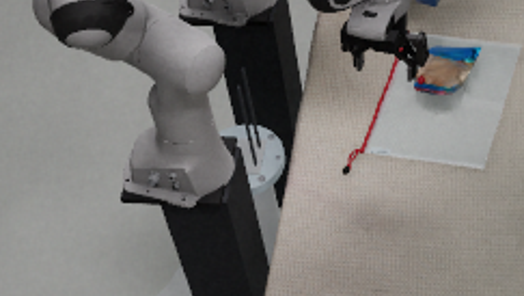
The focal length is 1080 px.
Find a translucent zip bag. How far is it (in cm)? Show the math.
Location: (479, 111)
Edges: (381, 93), (495, 129)
Size in pixels = sqrt((495 - 381)^2 + (129 - 93)^2) = 120 px
Physical size: about 23.6 cm
Distance = focal length * physical size / size in pixels = 1080 * 23.6 / 120 = 212.4 cm
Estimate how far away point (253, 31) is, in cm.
239.5
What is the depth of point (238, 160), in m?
2.157
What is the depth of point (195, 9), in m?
2.405
